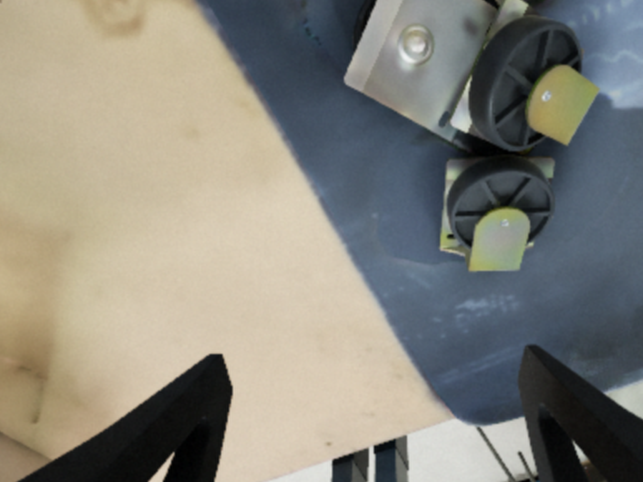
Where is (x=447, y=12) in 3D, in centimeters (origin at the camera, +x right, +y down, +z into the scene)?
(5.3, -8.7, 16.0)

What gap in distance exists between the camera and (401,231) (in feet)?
0.728

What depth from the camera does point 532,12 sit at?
0.154m

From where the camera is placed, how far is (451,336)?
243 millimetres

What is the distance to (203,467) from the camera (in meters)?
0.098

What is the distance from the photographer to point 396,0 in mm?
162

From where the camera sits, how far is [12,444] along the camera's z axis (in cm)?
31.8

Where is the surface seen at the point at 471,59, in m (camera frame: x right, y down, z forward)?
(0.064, -0.073, 0.165)

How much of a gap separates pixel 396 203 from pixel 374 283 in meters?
0.048

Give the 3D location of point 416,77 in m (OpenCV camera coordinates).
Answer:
(0.043, -0.066, 0.171)

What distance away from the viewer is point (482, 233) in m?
0.186

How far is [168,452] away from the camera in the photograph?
0.278 feet

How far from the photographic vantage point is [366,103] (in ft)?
0.657
